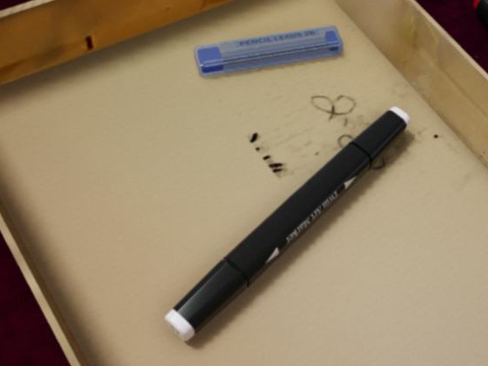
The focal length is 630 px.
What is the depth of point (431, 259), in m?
0.28
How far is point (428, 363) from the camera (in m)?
0.26
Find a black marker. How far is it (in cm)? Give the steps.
Location: (264, 242)
Edges: (286, 198), (311, 226)
Apparent span = sqrt((311 - 286)^2 + (226 - 198)^2) = 38 px
Actual span: about 1.6 cm
Distance = focal length * actual span / apparent span = 630 * 1.6 / 38 = 26.5 cm
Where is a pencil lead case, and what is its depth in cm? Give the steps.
Location: (284, 44)
Edges: (279, 33), (283, 63)
Apparent span = sqrt((283 - 279)^2 + (63 - 33)^2) = 30 px
Actual span: about 1.6 cm
Distance = focal length * actual span / apparent span = 630 * 1.6 / 30 = 33.6 cm
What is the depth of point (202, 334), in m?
0.25
